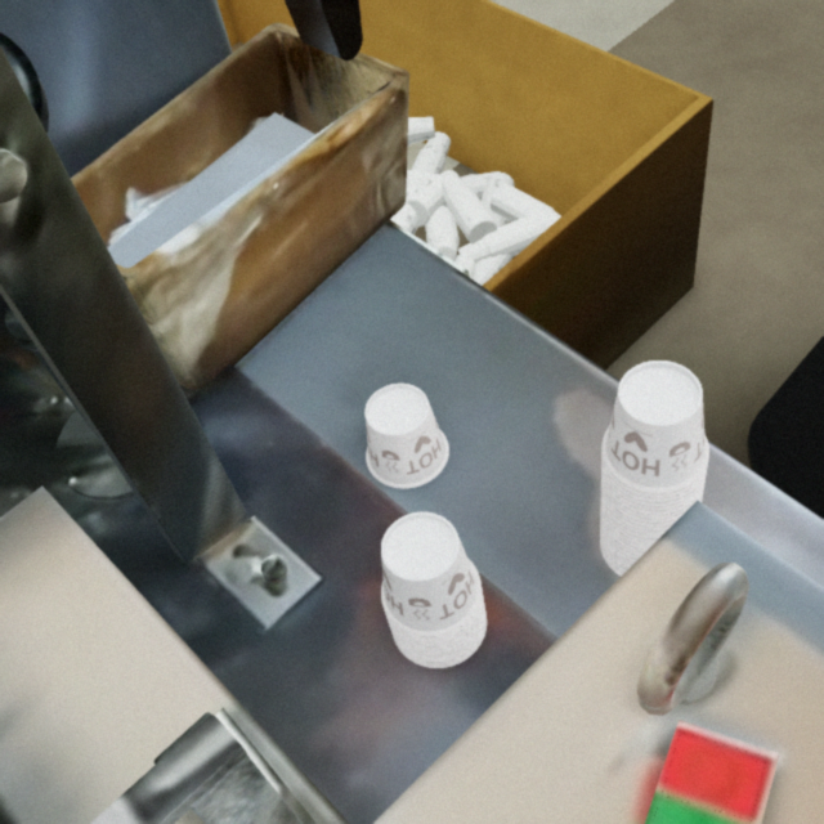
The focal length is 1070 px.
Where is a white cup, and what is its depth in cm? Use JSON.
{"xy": [403, 443], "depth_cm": 57.0}
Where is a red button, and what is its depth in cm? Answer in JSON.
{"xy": [724, 779], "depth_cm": 29.1}
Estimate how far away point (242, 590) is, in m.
0.558
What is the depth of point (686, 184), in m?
1.364
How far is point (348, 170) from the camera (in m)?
0.664
